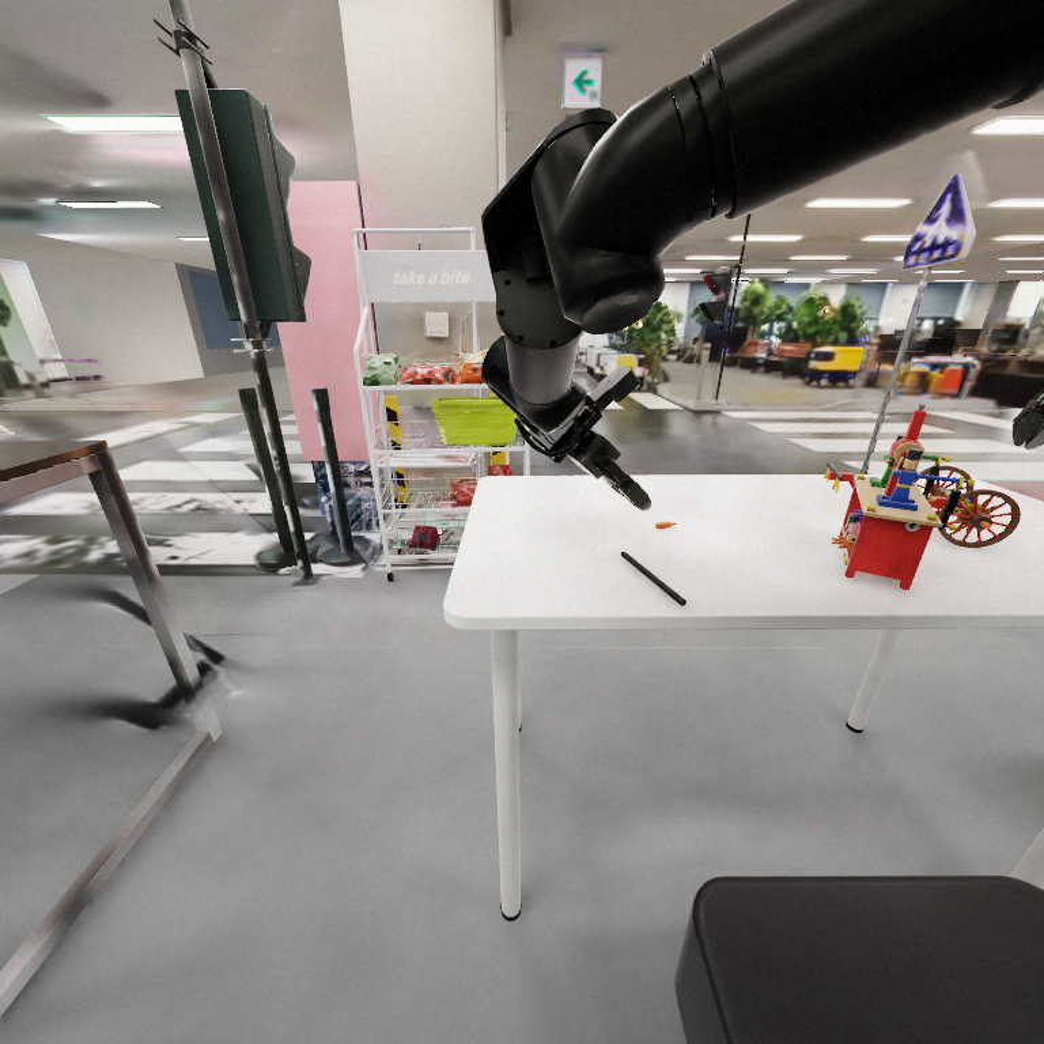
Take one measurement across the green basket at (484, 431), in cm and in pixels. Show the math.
Actual size ~ 21.5 cm
Edge pixels: (475, 396), (475, 445)
Apparent size = 445 - 396 = 49 px
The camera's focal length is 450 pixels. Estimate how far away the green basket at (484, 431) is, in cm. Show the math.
Distance = focal length * actual size / apparent size = 450 * 21.5 / 49 = 197.4 cm
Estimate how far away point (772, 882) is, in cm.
70.1
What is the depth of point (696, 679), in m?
1.567
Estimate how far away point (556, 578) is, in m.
0.661
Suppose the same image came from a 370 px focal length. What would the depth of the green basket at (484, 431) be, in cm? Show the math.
Distance = focal length * actual size / apparent size = 370 * 21.5 / 49 = 162.3 cm
